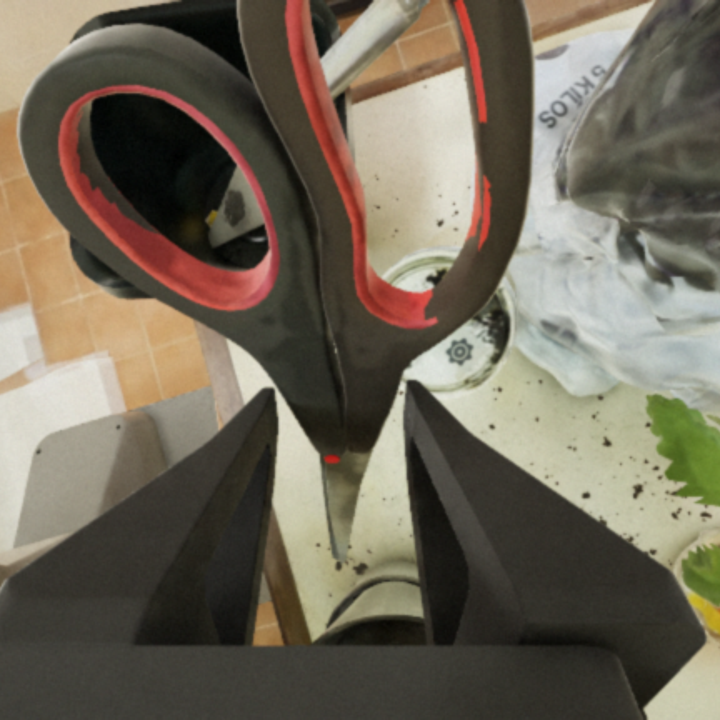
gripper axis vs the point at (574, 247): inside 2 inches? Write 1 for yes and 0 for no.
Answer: 0
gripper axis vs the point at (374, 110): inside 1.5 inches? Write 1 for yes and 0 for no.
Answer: 1
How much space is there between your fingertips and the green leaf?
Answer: The green leaf lies roughly 9.6 inches from the fingertips.
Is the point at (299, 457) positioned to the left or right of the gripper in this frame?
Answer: In this image, the point at (299, 457) sits on the gripper's left.
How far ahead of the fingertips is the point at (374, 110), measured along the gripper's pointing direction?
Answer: Moving straight along its axis, the tool tip reaches the level of the point at (374, 110) after 14.9 inches.
